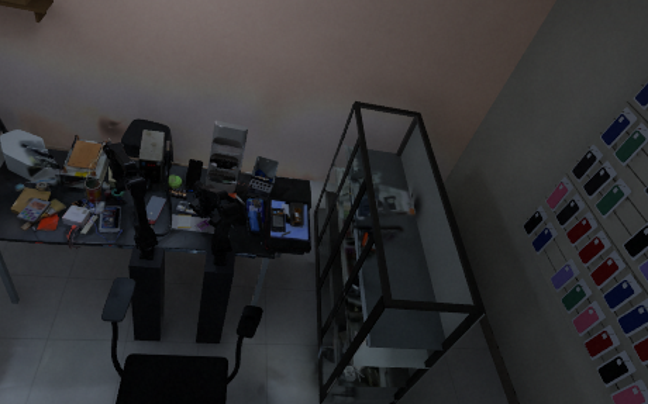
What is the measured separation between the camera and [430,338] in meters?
2.207

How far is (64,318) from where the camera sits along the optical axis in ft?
8.299

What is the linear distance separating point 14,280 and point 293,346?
169.4 centimetres

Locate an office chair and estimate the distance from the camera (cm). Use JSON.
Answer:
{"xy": [185, 387], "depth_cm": 201.0}

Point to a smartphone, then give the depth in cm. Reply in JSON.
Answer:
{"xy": [28, 213], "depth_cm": 205.8}

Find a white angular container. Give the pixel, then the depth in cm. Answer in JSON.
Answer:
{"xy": [17, 141], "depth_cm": 223.3}

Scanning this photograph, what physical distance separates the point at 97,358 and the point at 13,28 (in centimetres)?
206.1

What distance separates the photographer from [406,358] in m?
2.330

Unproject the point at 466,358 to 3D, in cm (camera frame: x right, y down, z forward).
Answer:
(96.9, 106.1, 304.7)

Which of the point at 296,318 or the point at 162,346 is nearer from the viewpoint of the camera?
the point at 162,346

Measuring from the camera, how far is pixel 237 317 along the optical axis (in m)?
2.814

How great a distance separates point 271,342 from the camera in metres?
2.756

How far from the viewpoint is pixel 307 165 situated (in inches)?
147.93

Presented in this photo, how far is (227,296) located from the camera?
2301 millimetres

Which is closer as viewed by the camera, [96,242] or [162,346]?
[96,242]

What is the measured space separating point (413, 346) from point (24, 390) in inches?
76.97

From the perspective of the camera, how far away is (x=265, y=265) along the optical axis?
2.421m

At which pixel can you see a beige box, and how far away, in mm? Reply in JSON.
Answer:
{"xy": [147, 151], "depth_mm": 2334}

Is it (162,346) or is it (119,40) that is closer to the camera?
(162,346)

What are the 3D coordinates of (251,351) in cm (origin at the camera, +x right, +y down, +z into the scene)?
(-43.7, 89.8, 268.6)

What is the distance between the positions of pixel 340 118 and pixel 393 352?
1820mm
